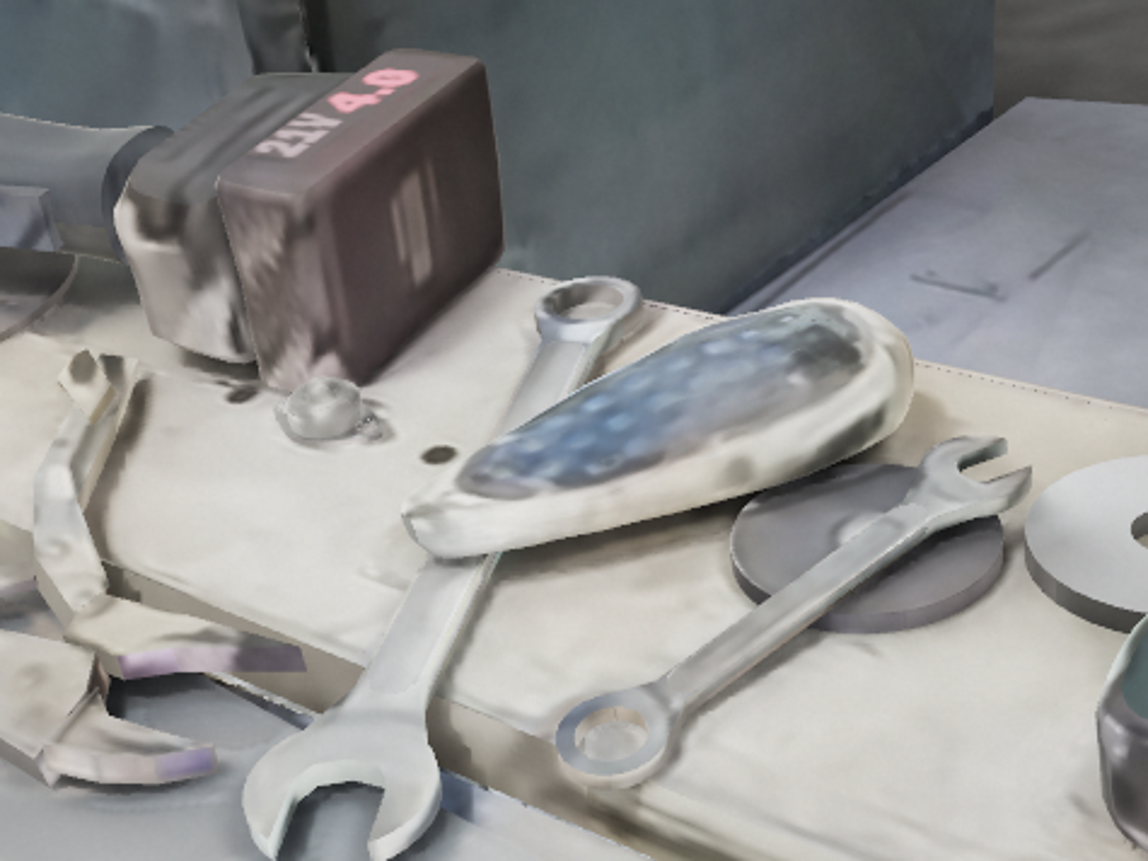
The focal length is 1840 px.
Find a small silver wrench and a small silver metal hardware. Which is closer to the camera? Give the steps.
Small silver wrench: at (813, 588), depth ≈ 47.3 cm
Small silver metal hardware: at (315, 409), depth ≈ 59.4 cm
Comparison: 47.3 < 59.4
Closer: small silver wrench
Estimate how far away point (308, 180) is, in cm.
58.7
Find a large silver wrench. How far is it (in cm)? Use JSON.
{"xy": [404, 683], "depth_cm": 47.5}
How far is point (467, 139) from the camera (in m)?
0.65
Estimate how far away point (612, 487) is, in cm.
50.5
